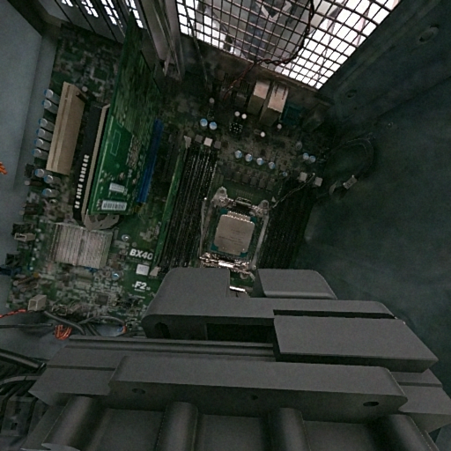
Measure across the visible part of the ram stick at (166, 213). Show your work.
True size ≈ 13.5 cm
Edges: (153, 270), (185, 141)
Size in pixels = √((185 − 153)² + (270 − 141)²) = 133 px
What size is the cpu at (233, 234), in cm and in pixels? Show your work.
True size ≈ 5.0 cm
Edges: (228, 253), (239, 213)
Size in pixels = √((239 − 228)² + (253 − 213)²) = 41 px
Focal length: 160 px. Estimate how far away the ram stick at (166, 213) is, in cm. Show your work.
Distance = focal length × true size ÷ size in pixels = 160 × 13.5 ÷ 133 = 16.2 cm
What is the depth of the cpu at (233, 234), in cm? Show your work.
Distance = focal length × true size ÷ size in pixels = 160 × 5.0 ÷ 41 = 19.5 cm
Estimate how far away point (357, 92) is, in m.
0.144
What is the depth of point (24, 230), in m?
0.165
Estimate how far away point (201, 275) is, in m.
0.048
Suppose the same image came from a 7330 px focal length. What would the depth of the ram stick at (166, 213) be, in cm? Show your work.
Distance = focal length × true size ÷ size in pixels = 7330 × 13.5 ÷ 133 = 744.0 cm
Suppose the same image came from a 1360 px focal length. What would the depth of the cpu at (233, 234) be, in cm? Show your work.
Distance = focal length × true size ÷ size in pixels = 1360 × 5.0 ÷ 41 = 165.9 cm
